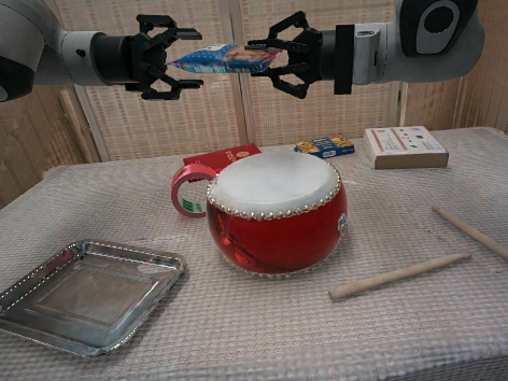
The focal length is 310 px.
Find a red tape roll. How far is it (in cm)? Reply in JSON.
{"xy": [185, 209], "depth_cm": 64.3}
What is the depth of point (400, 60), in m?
0.45
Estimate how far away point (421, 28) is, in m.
0.39
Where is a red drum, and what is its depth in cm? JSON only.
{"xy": [264, 222], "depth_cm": 43.2}
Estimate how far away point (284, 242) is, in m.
0.44
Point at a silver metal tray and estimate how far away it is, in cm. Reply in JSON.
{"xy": [90, 299], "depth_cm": 47.4}
